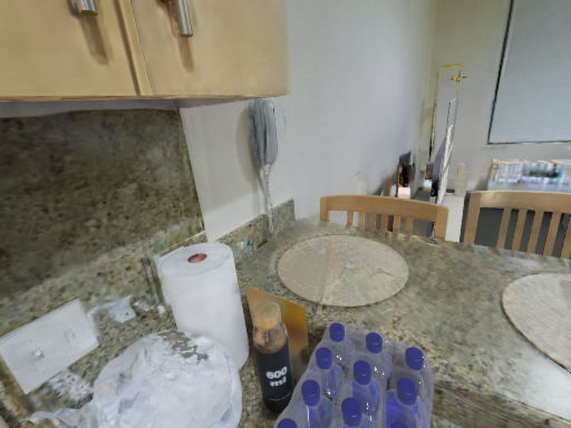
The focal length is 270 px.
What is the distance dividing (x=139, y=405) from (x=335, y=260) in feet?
1.90

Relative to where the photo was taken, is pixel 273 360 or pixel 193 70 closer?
pixel 193 70

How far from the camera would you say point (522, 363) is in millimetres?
466

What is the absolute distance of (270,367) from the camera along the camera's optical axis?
49.0cm

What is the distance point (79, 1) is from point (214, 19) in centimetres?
16.5

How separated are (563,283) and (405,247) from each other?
35.9 centimetres

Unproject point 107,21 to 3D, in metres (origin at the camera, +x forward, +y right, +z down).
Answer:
(0.227, -0.150, -0.162)

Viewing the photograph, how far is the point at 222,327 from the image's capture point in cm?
57.0

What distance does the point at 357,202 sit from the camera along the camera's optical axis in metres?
1.09

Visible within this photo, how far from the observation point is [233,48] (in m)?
0.35

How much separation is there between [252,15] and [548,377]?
0.72 m

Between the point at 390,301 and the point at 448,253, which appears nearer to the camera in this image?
the point at 390,301

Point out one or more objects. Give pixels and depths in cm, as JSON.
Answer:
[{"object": "woven placemat", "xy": [352, 263], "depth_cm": 79.3}, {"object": "white paper towel roll", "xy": [185, 281], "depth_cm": 51.2}, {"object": "wooden chair", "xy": [506, 197], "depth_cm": 100.0}, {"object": "black bottle", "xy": [265, 357], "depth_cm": 48.2}]

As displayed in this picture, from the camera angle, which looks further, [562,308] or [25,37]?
[562,308]

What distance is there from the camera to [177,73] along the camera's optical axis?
28.9cm

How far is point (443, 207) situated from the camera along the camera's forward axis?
0.92 metres

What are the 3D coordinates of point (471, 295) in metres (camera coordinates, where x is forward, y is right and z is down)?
(0.633, 0.436, 0.192)

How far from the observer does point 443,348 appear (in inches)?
20.01
